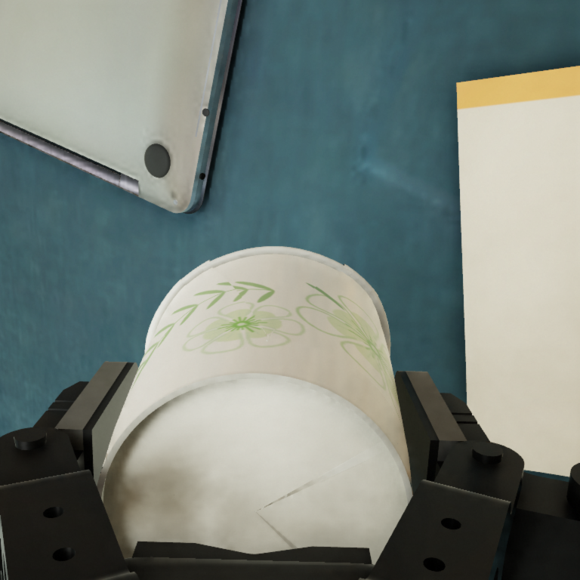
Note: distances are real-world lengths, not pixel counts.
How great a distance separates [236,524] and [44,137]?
0.309 m

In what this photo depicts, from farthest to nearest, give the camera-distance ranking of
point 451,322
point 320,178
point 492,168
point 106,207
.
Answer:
point 106,207 → point 320,178 → point 451,322 → point 492,168

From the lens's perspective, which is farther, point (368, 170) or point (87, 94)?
point (87, 94)

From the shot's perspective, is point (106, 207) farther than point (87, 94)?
Yes

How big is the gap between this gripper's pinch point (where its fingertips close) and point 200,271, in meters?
0.046

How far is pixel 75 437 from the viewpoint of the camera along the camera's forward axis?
0.394ft

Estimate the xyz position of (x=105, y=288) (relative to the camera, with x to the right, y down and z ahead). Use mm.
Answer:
(-105, -1, 388)

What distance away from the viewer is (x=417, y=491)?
0.093 meters

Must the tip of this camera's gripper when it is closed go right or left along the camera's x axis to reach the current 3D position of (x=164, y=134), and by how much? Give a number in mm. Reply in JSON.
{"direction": "left", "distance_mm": 53}

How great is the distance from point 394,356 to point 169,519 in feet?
0.622

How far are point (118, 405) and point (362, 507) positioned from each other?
54 mm

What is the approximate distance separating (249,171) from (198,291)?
0.538 ft

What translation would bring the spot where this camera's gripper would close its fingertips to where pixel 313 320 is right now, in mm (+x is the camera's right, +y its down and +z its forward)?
(10, -21, -24)

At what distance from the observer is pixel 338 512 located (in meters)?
0.115

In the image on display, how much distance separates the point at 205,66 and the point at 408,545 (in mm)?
263

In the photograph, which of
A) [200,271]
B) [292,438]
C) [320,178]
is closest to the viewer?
[292,438]

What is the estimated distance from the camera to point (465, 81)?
0.837 feet

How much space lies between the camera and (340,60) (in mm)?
282

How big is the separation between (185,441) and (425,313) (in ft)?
0.608

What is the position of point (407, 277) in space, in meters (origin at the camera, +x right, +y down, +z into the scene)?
(0.049, -0.005, 0.283)

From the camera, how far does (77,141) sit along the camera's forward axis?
1.169ft

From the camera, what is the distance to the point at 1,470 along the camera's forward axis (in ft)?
0.340

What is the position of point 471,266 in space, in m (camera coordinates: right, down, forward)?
(0.068, -0.009, 0.257)

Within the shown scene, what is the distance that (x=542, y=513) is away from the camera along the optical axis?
0.107 m

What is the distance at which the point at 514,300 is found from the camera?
0.250 meters

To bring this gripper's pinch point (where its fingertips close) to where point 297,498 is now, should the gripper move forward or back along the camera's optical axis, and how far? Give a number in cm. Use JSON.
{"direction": "back", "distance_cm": 4.2}

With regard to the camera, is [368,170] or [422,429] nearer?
[422,429]
